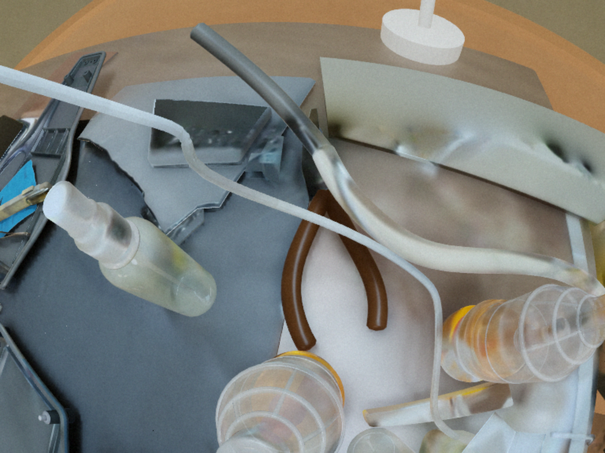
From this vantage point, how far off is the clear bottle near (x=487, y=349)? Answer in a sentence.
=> Its depth is about 0.109 metres.
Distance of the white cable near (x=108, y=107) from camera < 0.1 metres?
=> yes
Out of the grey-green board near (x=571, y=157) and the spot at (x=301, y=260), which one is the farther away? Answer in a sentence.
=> The grey-green board near (x=571, y=157) is the farther one.
